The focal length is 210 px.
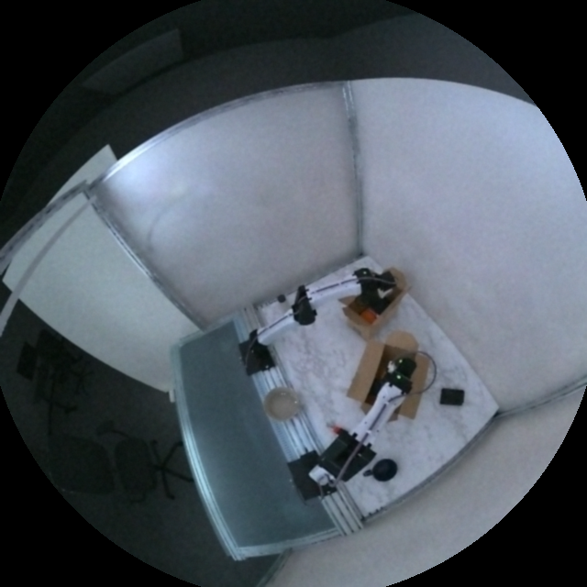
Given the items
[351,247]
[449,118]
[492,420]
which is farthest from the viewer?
[351,247]

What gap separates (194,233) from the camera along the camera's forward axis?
77.2cm

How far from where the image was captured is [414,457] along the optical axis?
1.775ft

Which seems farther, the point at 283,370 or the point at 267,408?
the point at 283,370

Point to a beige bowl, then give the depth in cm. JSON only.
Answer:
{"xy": [282, 410], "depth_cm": 78.1}

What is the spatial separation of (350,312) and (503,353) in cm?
65.3

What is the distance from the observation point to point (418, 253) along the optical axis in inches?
30.97

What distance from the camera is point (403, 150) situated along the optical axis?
56.2cm

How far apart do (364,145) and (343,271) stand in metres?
0.684

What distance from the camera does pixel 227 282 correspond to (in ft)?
3.342

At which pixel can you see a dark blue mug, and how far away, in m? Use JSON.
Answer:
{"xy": [386, 470], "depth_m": 0.539}

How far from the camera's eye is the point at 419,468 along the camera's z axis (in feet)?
1.655

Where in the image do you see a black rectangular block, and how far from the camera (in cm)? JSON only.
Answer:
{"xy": [457, 396], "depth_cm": 60.9}

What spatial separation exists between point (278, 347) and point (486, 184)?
1041mm

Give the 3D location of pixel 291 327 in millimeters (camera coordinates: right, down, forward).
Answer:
(-9, 132, 805)

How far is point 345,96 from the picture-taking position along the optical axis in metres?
0.573

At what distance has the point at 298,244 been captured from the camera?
104.3cm

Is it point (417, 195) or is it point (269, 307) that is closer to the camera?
point (417, 195)

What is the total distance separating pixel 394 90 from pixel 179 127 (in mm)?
707

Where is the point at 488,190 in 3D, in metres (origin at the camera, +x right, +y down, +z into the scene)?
(0.528, -0.279, 0.350)
